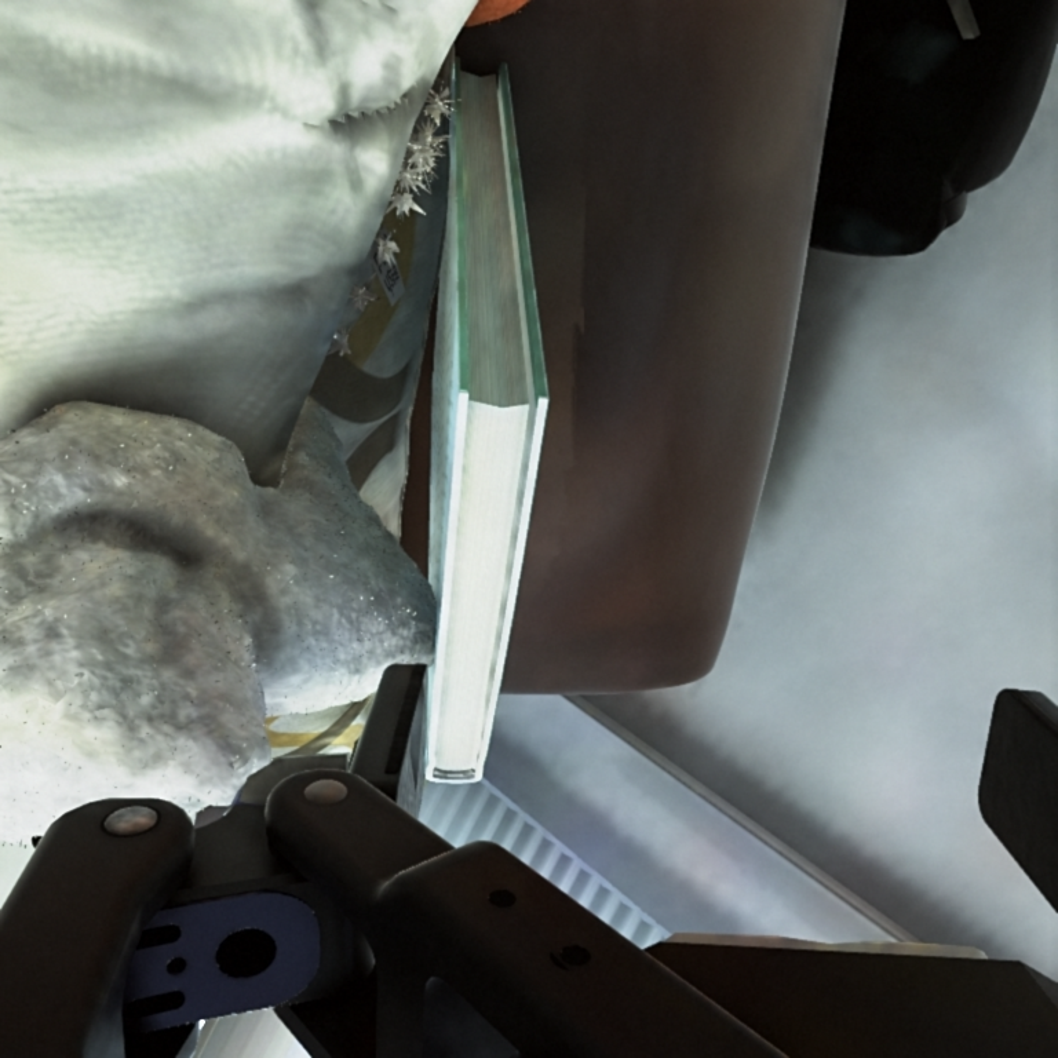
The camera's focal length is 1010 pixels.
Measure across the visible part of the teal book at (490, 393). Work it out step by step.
Physical size ≈ 27.4 cm
Edges: (474, 782), (504, 62)
Size in pixels = √((504 − 474)² + (782 − 62)²) = 721 px
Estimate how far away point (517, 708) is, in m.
0.918
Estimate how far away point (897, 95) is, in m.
0.704
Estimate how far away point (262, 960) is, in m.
0.104
